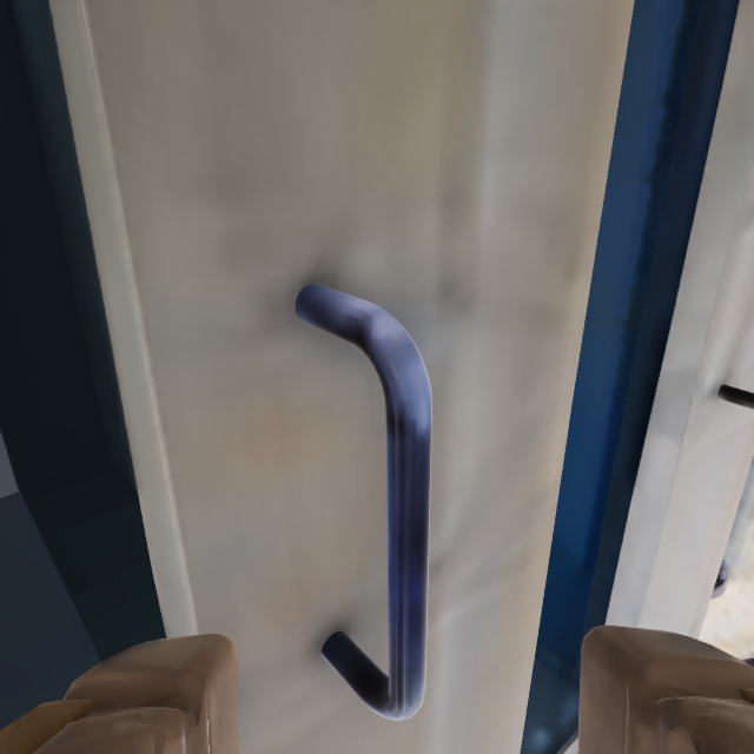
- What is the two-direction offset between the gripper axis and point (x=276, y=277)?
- 2 cm left, 6 cm up
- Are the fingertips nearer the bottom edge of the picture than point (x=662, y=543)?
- yes
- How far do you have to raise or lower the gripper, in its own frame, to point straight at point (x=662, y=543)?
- 7 cm down
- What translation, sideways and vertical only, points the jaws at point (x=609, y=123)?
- 6 cm right, 10 cm up
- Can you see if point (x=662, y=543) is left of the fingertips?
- no
